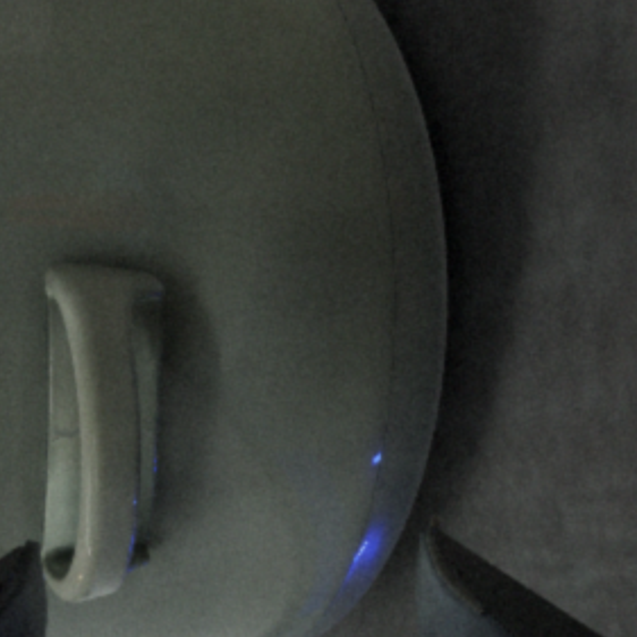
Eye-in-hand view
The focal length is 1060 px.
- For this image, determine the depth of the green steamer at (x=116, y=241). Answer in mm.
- It's about 226 millimetres away.
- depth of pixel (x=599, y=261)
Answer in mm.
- 249 millimetres or so.
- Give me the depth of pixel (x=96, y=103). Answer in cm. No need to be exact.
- Close to 23 centimetres.
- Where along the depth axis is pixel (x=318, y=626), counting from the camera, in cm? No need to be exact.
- 30 centimetres or so.
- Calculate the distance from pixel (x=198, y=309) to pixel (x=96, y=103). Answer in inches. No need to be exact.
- Around 2 inches, point to point.
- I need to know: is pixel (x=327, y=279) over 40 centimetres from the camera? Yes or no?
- No.
